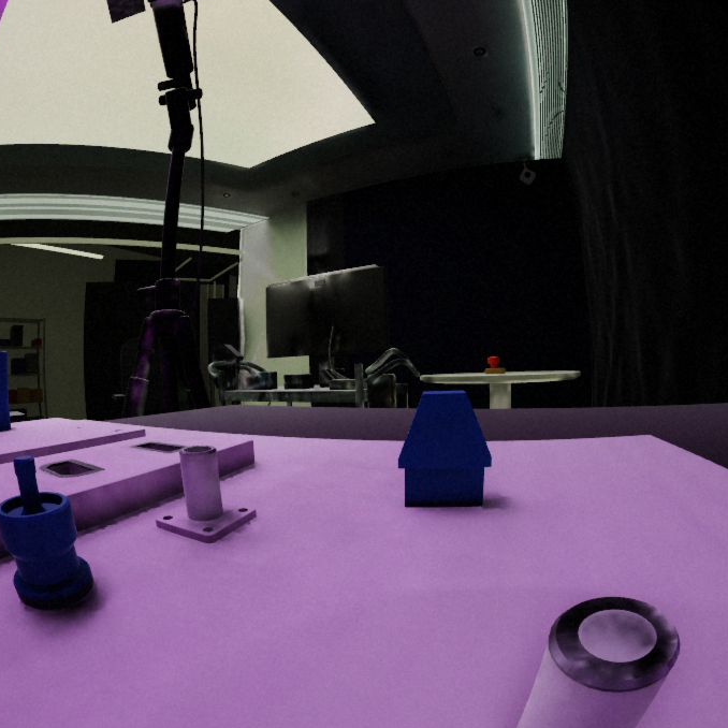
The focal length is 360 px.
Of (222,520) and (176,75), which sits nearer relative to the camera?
(222,520)

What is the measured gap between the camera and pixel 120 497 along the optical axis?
0.221 feet

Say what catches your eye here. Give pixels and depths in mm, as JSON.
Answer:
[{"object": "round table", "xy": [500, 388], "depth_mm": 1300}, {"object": "monitor", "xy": [329, 306], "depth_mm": 1360}, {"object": "cart", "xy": [296, 395], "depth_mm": 1086}, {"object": "light stand", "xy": [173, 346], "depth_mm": 430}, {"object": "blue stepped cylinder", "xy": [54, 534], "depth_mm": 32}]

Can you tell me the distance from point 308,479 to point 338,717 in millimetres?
84

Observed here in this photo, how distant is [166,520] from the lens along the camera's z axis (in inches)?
2.53

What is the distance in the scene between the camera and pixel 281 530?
6.7cm

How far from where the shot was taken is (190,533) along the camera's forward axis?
6.0 centimetres

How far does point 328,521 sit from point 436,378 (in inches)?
45.46

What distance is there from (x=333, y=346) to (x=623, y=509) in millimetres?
1307

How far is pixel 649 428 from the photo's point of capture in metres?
0.161

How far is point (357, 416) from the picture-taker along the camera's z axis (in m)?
0.302

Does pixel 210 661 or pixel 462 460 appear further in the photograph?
pixel 462 460

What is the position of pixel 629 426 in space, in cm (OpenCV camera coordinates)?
(16.1, 3.6, 17.4)

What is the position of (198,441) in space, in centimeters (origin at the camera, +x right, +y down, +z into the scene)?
(-6.0, 2.8, 11.9)

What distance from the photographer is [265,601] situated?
0.042 meters

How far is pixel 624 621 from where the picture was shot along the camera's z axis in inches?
0.48

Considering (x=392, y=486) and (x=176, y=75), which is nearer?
(x=392, y=486)

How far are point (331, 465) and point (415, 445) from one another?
0.169 feet
